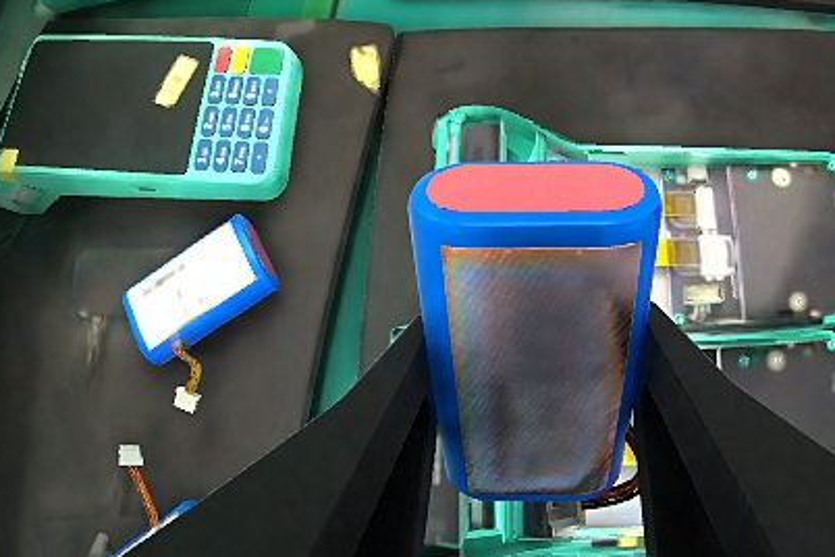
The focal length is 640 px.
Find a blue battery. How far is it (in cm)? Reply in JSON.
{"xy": [501, 319], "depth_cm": 9.0}
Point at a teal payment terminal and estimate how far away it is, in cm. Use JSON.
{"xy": [165, 146], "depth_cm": 24.9}
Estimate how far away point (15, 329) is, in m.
0.25
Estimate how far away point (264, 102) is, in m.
0.26
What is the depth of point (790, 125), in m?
0.28
